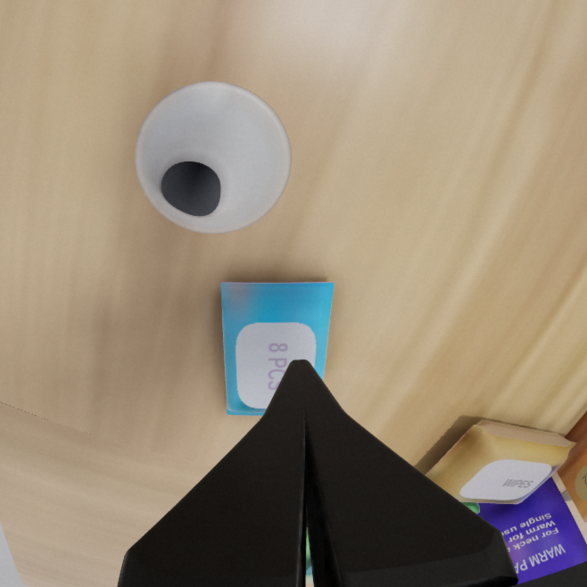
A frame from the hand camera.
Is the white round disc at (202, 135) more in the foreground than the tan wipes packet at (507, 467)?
Yes

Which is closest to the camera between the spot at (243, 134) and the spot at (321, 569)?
The spot at (321, 569)

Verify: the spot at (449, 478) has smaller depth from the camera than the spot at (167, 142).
No

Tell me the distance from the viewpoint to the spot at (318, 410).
8.0 centimeters

